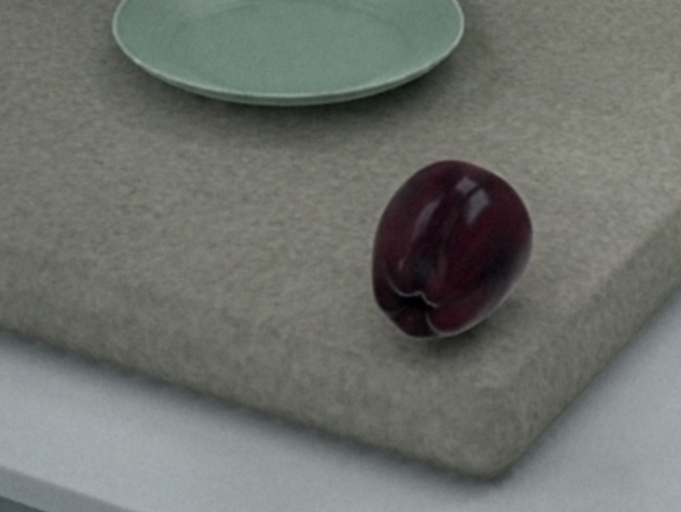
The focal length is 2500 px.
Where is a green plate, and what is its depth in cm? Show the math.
Location: (231, 37)
Edges: (112, 28), (463, 28)
Apparent span = 463 - 112 = 351 px
Real span: about 18.1 cm
Distance from the camera = focal length * real span / apparent span = 2500 * 18.1 / 351 = 128.9 cm
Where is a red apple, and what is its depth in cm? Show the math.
Location: (472, 230)
Edges: (382, 313), (511, 184)
Apparent span = sqrt((511 - 382)^2 + (313 - 184)^2) = 182 px
Real span: about 8.0 cm
Distance from the camera = focal length * real span / apparent span = 2500 * 8.0 / 182 = 109.9 cm
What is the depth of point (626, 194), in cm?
119.3
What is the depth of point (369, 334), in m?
1.075
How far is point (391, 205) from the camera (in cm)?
106.5
